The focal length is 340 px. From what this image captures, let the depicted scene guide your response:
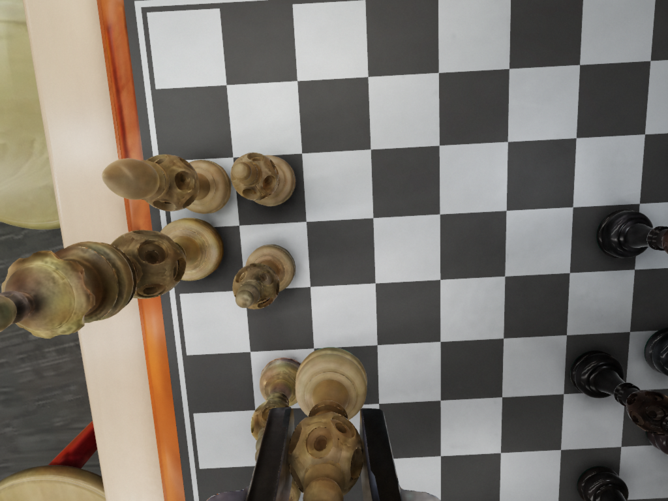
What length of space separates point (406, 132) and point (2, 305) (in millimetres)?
185

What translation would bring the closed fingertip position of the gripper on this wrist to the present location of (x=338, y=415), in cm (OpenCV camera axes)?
(0.3, -0.9, -1.1)

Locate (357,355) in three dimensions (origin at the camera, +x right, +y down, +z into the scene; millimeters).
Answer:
(15, 66, 216)

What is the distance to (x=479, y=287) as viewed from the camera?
0.210 metres

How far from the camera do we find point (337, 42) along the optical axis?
19.0 cm

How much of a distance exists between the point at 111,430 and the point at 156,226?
157 mm

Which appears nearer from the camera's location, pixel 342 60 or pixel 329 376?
pixel 329 376

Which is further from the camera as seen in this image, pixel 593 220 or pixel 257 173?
pixel 593 220

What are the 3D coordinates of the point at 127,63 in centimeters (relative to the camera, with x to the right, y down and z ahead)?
(-11.5, -10.4, 19.2)

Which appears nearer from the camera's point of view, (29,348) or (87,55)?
(87,55)

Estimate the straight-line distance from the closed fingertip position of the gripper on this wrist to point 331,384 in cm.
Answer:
1.7

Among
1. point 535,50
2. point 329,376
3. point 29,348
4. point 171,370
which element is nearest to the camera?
point 329,376

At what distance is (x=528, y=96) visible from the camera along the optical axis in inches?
7.66

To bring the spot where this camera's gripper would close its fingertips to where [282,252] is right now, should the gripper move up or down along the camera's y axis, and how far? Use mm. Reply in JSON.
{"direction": "up", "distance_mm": 56}

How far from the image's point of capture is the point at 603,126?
7.76 inches

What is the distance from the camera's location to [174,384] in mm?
218

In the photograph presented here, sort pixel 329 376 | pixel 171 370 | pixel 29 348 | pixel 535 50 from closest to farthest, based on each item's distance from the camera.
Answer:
pixel 329 376
pixel 535 50
pixel 171 370
pixel 29 348

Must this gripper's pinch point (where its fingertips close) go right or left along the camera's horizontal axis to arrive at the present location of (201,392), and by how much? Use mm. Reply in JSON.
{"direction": "left", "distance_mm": 82}

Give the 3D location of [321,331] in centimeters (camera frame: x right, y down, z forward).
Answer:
(-0.8, 5.0, 21.4)

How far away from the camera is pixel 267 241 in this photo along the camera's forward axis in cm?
20.6

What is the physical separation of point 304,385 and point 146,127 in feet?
0.549

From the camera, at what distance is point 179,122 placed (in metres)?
0.196

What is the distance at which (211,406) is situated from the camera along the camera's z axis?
0.220 metres

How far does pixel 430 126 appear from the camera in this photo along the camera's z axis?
0.197 m

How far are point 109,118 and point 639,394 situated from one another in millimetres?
337

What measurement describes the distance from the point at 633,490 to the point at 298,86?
33.6 centimetres

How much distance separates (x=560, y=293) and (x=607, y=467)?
125mm
